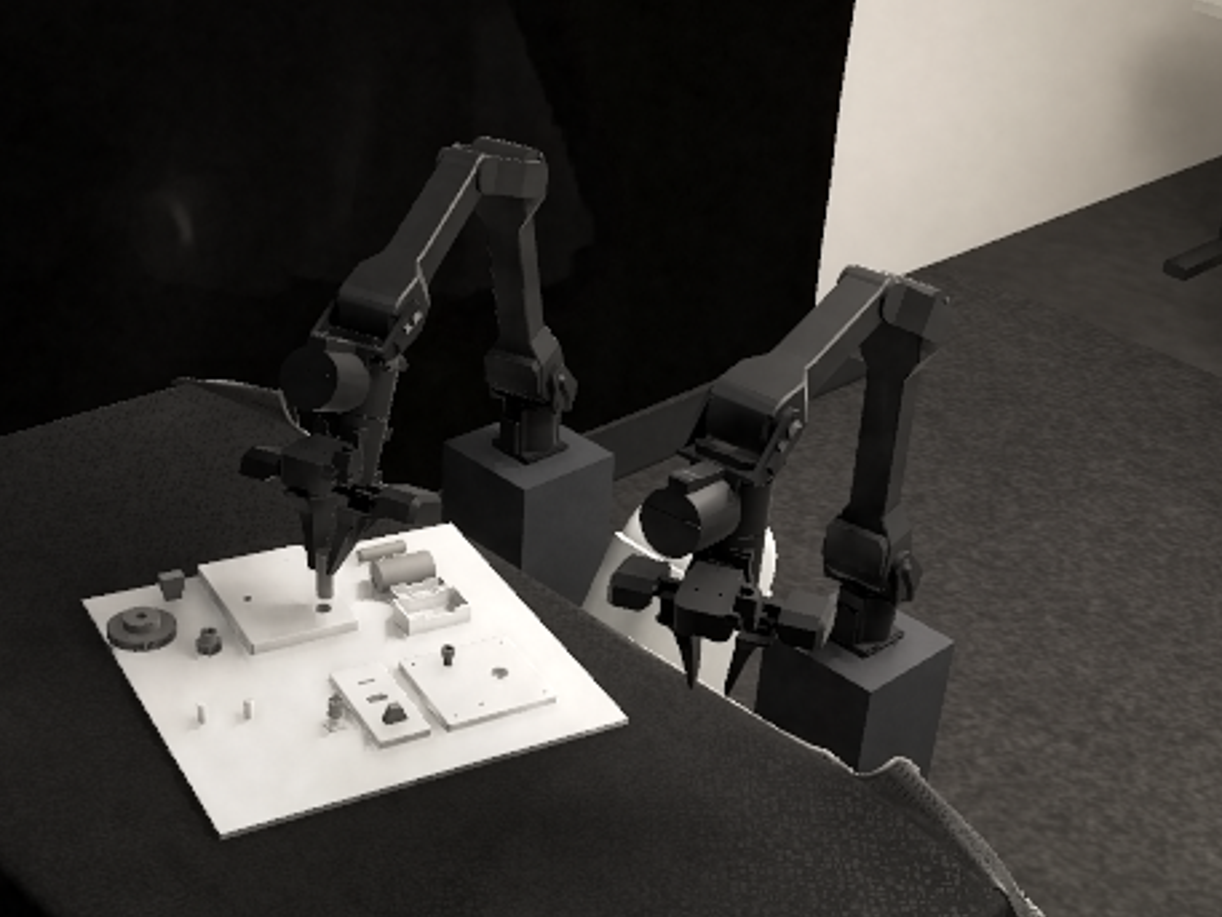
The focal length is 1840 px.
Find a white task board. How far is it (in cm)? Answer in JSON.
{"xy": [255, 771], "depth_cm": 157.9}
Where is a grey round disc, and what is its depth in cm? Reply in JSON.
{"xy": [159, 629], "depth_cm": 172.0}
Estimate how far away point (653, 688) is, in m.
1.765
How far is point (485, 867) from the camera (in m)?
1.521
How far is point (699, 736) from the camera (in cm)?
170.8
